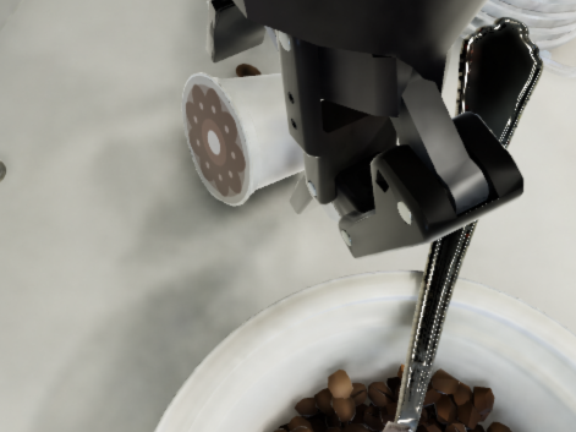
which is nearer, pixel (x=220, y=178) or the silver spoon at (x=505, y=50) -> silver spoon at (x=505, y=50)
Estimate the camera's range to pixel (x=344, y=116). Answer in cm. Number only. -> 18.1
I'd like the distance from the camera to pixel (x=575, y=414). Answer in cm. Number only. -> 19.9
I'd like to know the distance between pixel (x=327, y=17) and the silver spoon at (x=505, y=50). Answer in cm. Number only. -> 10.1
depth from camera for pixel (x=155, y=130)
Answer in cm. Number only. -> 27.9
